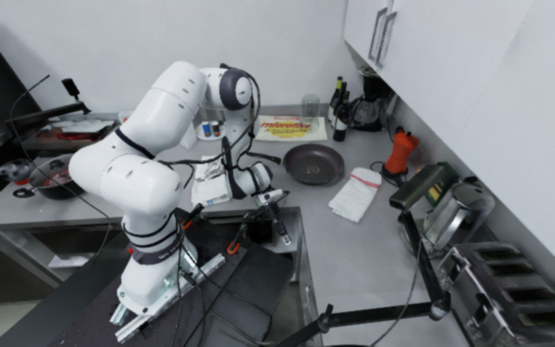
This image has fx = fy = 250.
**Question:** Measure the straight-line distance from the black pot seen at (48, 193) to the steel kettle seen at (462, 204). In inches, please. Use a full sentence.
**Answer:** Between the black pot seen at (48, 193) and the steel kettle seen at (462, 204), the distance is 65.5 inches.

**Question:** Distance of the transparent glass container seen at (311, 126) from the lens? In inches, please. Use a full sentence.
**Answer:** The range from the camera to the transparent glass container seen at (311, 126) is 59.2 inches.

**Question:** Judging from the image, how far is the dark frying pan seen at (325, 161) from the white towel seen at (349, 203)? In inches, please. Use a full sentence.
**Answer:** The segment joining the dark frying pan seen at (325, 161) and the white towel seen at (349, 203) has a length of 12.3 inches.

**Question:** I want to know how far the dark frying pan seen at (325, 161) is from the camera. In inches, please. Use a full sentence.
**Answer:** The range from the camera to the dark frying pan seen at (325, 161) is 53.7 inches.

